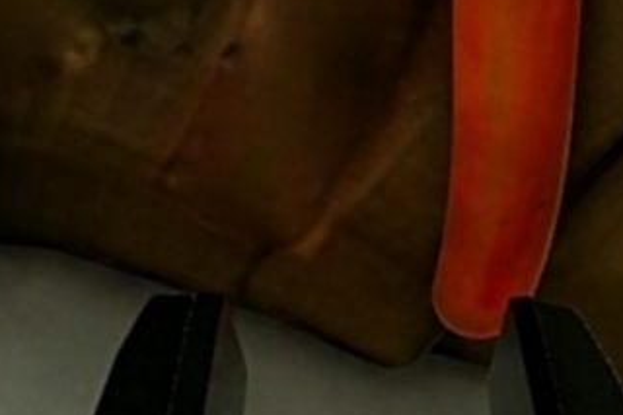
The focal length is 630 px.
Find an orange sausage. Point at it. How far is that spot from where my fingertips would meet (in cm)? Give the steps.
Where the fingertips would meet: pixel (367, 343), depth ≈ 10.9 cm
Orange sausage: pixel (503, 164), depth ≈ 11.7 cm
Ahead = object depth - fingertip depth = 11.7 - 10.9 = 0.8 cm
Right of the fingertips ≈ 2.6 cm
Down from the fingertips ≈ -3.2 cm
Total distance = √(ahead² + right² + down²) = √(0.8² + 2.6² + (-3.2)²) = 4.2 cm
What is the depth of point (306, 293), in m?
0.174
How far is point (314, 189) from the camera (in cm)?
15.3
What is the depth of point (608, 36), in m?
0.113
